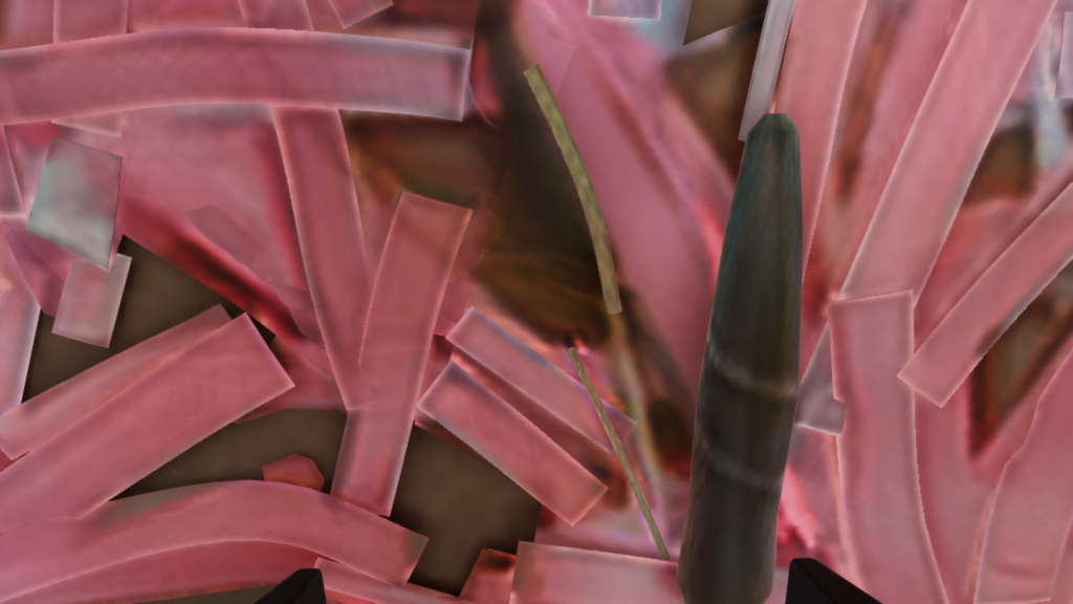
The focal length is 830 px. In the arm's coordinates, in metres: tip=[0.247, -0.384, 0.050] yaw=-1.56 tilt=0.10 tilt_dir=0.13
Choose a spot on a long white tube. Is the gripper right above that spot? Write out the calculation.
Long white tube: at (759, 94)
Where the gripper would land: (551, 402)
Error right in the image ≈ 0.039 m
Error up in the image ≈ 0.063 m
Image right, in the arm's axes = (cos(yaw), sin(yaw)) = (cos(-1.56), sin(-1.56)) = (0.011, -1.000)
Image up, in the arm's axes = (-sin(yaw), cos(yaw)) = (1.000, 0.011)
Move = error right × image right + error up × image up = 0.039 × (0.011, -1.000) + 0.063 × (1.000, 0.011) = (0.063, -0.038) m
Target = tip + move = (0.247, -0.384) + (0.063, -0.038) = (0.310, -0.422) m
Distance to move = √(0.063² + (-0.038)²) = 0.074 m
Lined up (within 0.02 m)? 0.074 ≥ 0.02, so no
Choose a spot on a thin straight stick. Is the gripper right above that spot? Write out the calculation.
Thin straight stick: at (631, 474)
Where the gripper would land: (551, 402)
Error right in the image ≈ 0.017 m
Error up in the image ≈ -0.015 m
Image right, in the arm's axes = (cos(yaw), sin(yaw)) = (cos(-1.56), sin(-1.56)) = (0.011, -1.000)
Image up, in the arm's axes = (-sin(yaw), cos(yaw)) = (1.000, 0.011)
Move = error right × image right + error up × image up = 0.017 × (0.011, -1.000) + (-0.015) × (1.000, 0.011) = (-0.015, -0.017) m
Target = tip + move = (0.247, -0.384) + (-0.015, -0.017) = (0.232, -0.401) m
Distance to move = √((-0.015)² + (-0.017)²) = 0.023 m
Lined up (within 0.02 m)? 0.023 ≥ 0.02, so no
